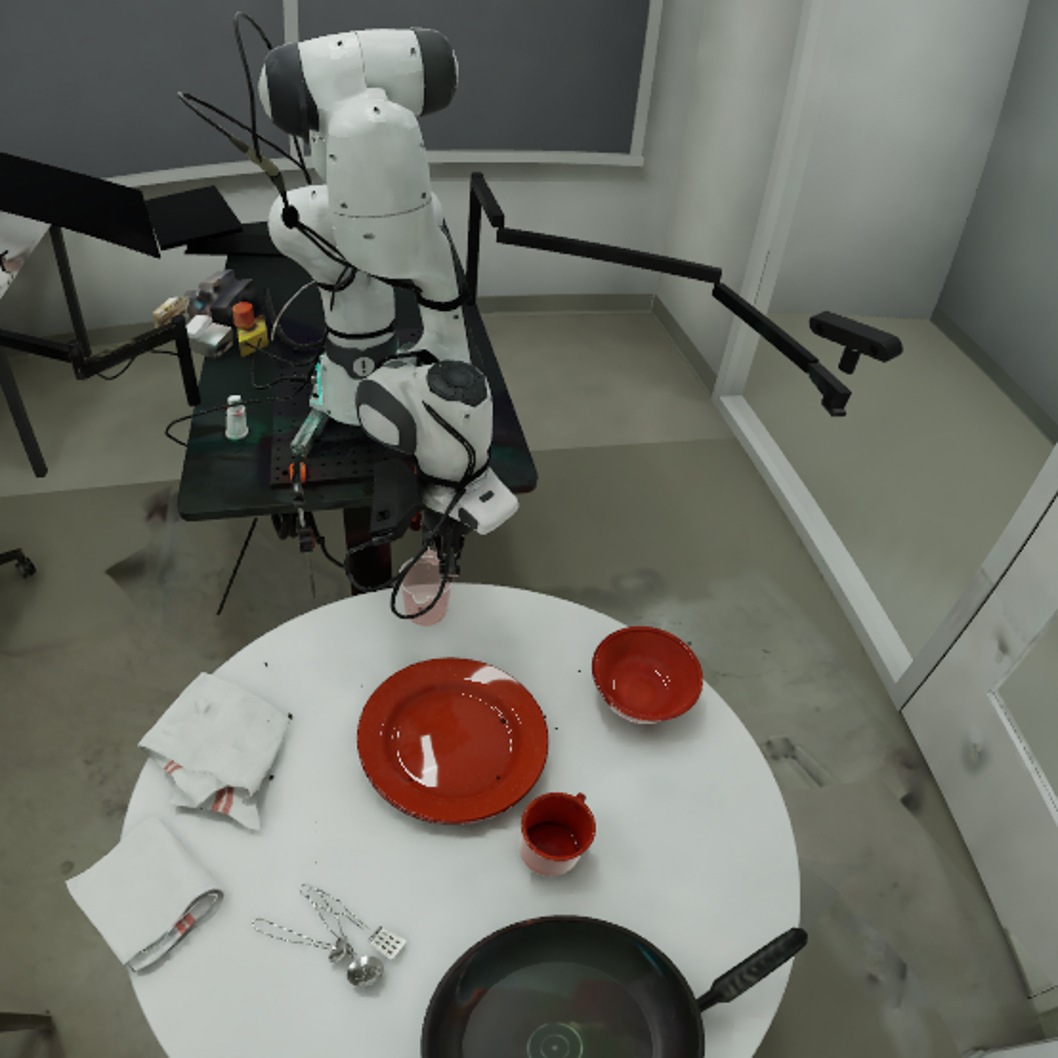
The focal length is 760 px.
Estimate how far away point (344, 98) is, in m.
0.703
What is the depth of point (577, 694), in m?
1.088
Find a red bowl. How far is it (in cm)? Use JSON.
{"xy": [659, 663], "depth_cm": 111.1}
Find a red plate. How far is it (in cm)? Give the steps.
Position in the image: (449, 745)
Endpoints: (357, 740), (547, 740)
Span in the image = 547 - 357 = 190 px
Real span: about 25.7 cm
Distance from the camera = focal length * real span / span in the image = 760 * 25.7 / 190 = 102.8 cm
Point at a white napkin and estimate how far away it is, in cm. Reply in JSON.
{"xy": [157, 864], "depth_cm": 83.6}
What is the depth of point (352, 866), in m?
0.886
